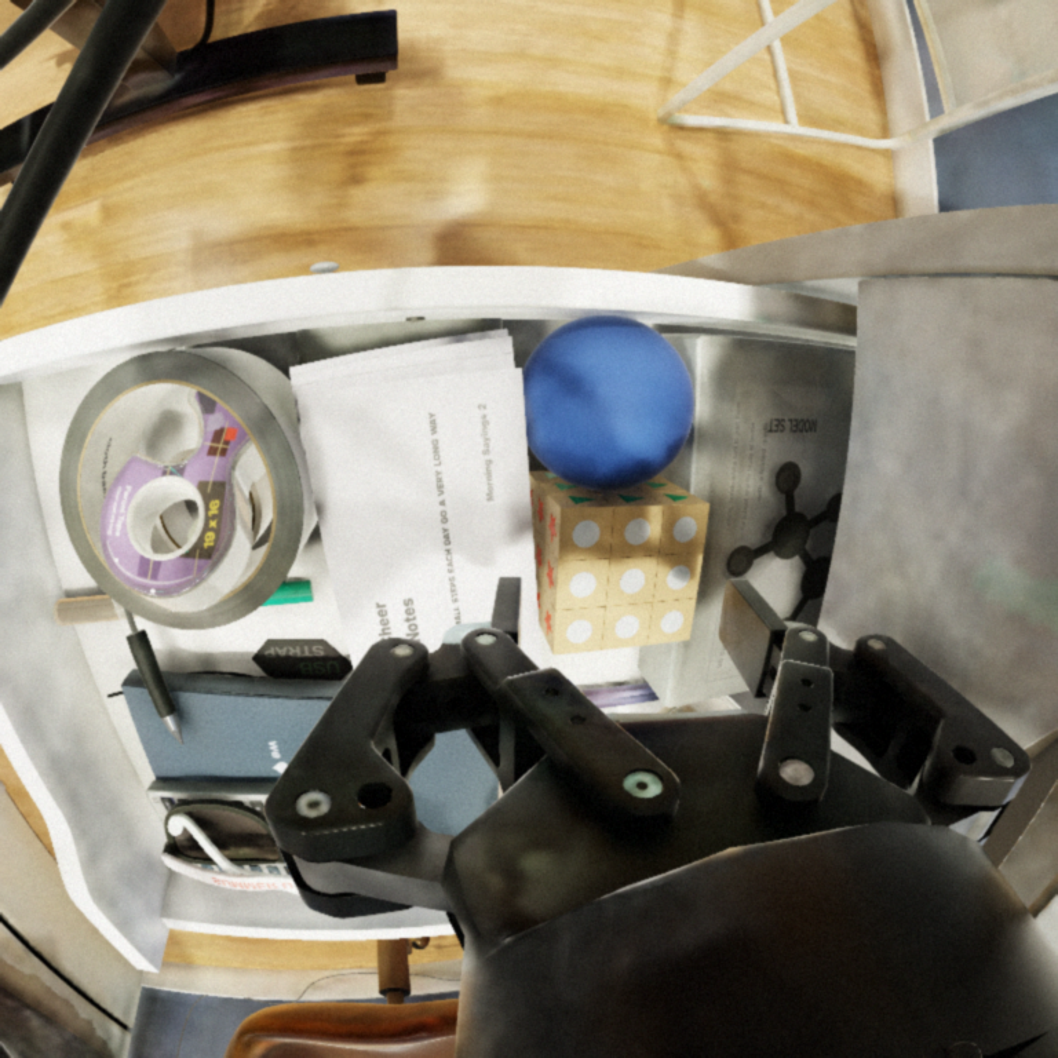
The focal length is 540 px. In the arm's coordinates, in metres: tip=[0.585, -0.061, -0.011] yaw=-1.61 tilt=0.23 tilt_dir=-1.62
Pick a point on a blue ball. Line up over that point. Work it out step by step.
Blue ball: pixel (621, 371)
Going straight down, the gripper lands at: (607, 578)
Error right in the picture ~ -0.001 m
Error up in the picture ~ 0.070 m
Picture right, in the arm's axes = (cos(yaw), sin(yaw)) = (cos(-1.61), sin(-1.61)) = (-0.039, -0.999)
Picture up, in the arm's axes = (-sin(yaw), cos(yaw)) = (0.999, -0.039)
Move = error right * picture right + error up * picture up = -0.001 * (-0.039, -0.999) + 0.070 * (0.999, -0.039) = (0.070, -0.002) m
Target = tip + move = (0.585, -0.061) + (0.070, -0.002) = (0.655, -0.063) m
Length of the move = sqrt(0.070**2 + (-0.002)**2) = 0.070 m
Already lined up (within 0.02 m)? 0.070 >= 0.02, so no
